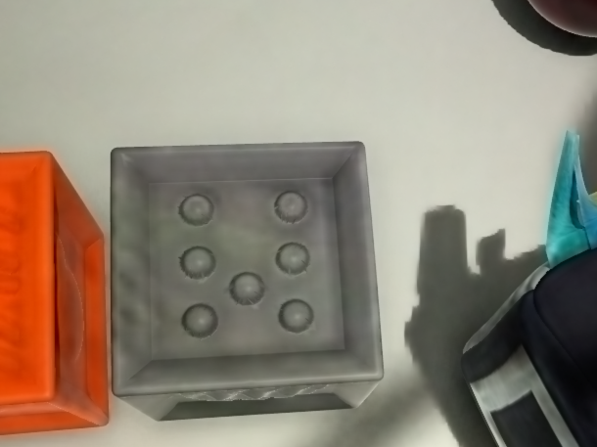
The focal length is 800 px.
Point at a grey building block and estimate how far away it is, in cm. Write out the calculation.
Location: (263, 327)
Opposite edges: (110, 284), (376, 277)
Size in pixels = sqrt((376 - 110)^2 + (284 - 277)^2) = 266 px
True size ≈ 5.5 cm
Distance from the camera = focal length * true size / size in pixels = 800 * 5.5 / 266 = 16.5 cm
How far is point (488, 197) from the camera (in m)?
0.235
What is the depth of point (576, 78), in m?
0.248
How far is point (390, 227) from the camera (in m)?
0.230
